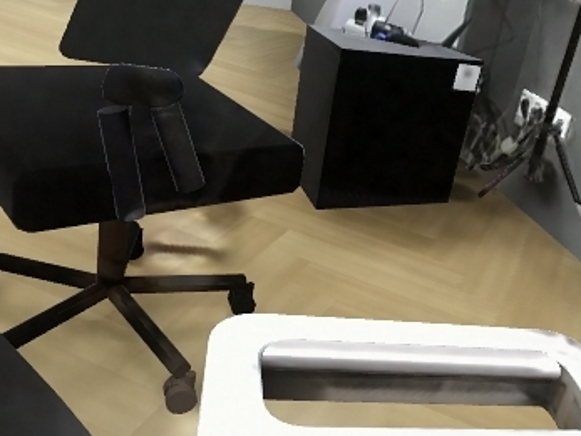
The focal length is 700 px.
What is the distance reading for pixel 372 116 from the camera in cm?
196.7

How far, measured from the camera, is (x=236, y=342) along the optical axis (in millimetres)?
203

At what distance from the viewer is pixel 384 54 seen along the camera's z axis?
6.191ft

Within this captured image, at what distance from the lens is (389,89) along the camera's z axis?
1.946m

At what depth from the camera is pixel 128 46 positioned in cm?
112.1

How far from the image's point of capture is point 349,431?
17.6 cm

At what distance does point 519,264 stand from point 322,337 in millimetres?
1845

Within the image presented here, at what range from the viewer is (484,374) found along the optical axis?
0.700 feet

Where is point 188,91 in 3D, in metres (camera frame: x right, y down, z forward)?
(-0.192, -0.243, 1.359)

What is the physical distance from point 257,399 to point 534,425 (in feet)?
4.260

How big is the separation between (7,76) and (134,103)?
44.6 cm

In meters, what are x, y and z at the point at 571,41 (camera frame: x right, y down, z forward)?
(0.731, -0.461, 1.727)

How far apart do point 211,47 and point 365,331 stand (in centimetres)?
95.0

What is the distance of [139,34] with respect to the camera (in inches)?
43.74

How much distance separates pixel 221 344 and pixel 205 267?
4.891 feet

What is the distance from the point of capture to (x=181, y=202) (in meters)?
1.099

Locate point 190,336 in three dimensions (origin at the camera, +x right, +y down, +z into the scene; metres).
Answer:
(-0.197, 0.236, 1.439)
